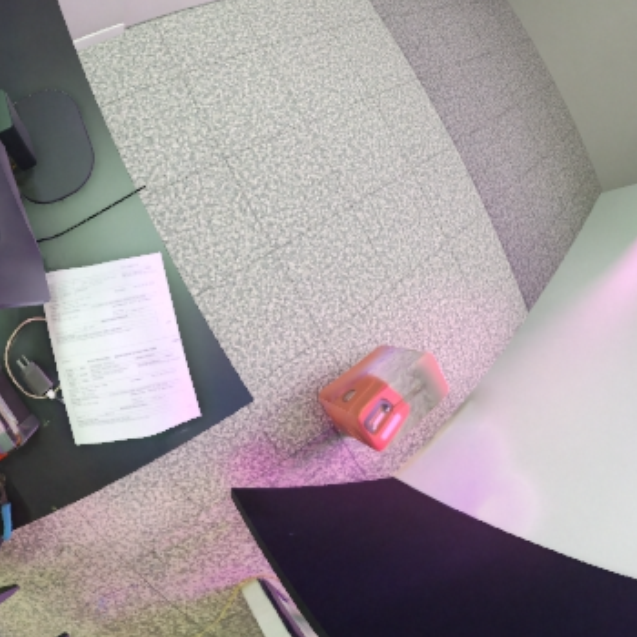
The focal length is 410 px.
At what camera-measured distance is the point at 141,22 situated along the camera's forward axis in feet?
4.047

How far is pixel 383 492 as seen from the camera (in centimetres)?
163.0

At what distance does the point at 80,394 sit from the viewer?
0.568 metres

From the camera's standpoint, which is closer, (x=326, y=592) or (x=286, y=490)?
(x=326, y=592)

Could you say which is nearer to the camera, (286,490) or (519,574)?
(519,574)

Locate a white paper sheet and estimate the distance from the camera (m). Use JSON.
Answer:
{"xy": [146, 372], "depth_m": 0.607}

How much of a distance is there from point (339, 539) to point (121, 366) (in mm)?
958

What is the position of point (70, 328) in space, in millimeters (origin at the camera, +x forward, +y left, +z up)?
(561, 388, -35)

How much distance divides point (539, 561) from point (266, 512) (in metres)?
0.909

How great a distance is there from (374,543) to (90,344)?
3.472 feet

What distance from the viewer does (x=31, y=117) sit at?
52.1 centimetres

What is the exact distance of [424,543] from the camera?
46.46 inches

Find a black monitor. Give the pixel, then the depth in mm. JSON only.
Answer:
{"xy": [37, 146], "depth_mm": 532}

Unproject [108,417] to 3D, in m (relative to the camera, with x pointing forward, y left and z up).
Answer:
(0.581, 0.327, -0.175)

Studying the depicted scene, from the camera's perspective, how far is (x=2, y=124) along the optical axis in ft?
1.252

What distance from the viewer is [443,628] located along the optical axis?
73.6cm

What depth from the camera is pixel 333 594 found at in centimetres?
88.9

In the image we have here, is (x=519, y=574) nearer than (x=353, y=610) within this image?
No

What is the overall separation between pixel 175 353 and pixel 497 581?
1.046 m
